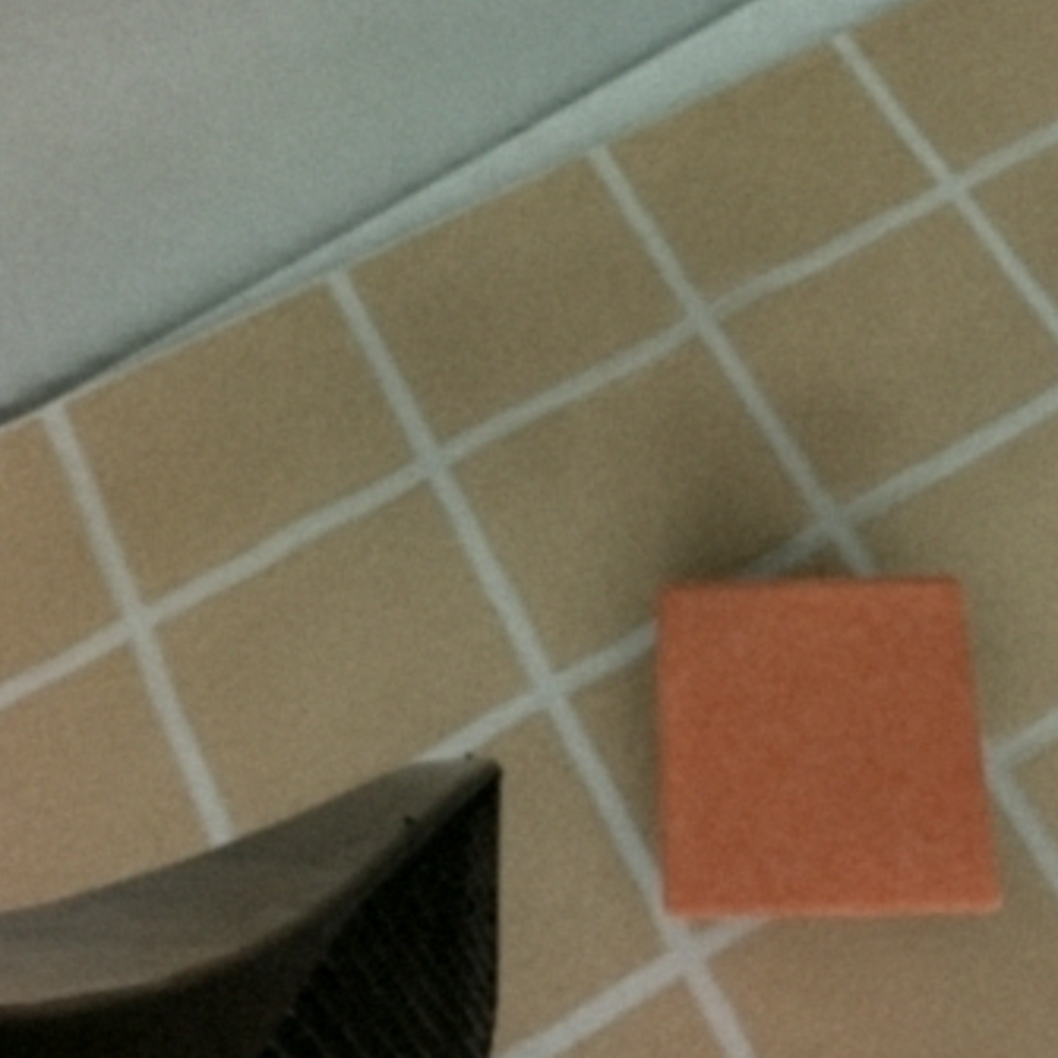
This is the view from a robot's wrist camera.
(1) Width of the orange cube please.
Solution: 3.4 cm
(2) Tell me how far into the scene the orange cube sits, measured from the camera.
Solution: 12.0 cm
